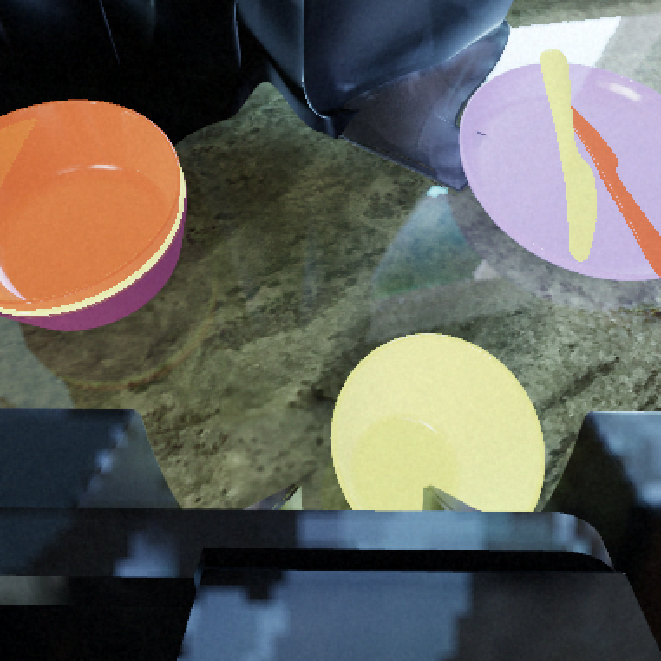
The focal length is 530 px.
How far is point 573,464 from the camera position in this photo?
56 millimetres

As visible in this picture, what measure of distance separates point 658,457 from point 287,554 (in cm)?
3.1

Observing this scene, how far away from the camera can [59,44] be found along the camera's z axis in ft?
1.119

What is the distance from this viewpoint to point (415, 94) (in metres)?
0.360

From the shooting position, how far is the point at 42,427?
5.3 cm

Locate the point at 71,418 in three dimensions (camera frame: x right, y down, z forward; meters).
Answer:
(-0.023, 0.007, 0.053)

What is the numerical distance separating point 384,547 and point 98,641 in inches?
0.94

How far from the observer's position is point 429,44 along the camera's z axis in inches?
13.41

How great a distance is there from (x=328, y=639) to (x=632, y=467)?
1.08 inches

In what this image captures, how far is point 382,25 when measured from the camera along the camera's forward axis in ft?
1.008

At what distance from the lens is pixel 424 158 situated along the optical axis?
1.144ft

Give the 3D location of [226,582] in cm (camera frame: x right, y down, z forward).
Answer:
(-0.7, 1.6, 4.1)

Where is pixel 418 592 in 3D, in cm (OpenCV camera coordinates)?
(0.6, 1.6, 4.0)

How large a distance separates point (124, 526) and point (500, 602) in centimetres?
2.6

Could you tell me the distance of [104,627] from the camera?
1.84 inches

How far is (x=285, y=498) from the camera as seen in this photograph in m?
0.138
